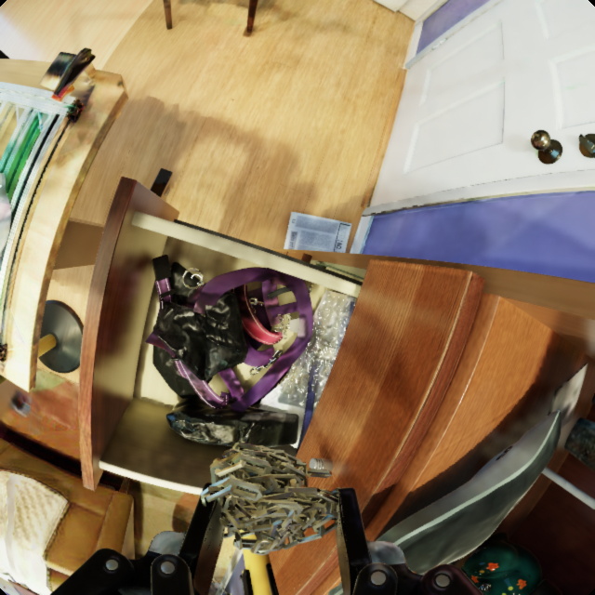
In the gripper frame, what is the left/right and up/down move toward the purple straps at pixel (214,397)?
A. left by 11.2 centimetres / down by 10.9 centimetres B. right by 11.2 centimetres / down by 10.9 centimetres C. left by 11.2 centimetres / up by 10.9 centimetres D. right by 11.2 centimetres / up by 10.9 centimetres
A.
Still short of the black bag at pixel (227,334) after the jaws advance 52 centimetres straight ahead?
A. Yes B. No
B.
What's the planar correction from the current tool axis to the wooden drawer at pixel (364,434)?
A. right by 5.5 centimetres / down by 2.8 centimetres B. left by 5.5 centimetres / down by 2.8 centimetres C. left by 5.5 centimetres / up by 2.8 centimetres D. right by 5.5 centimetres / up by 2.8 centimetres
A.
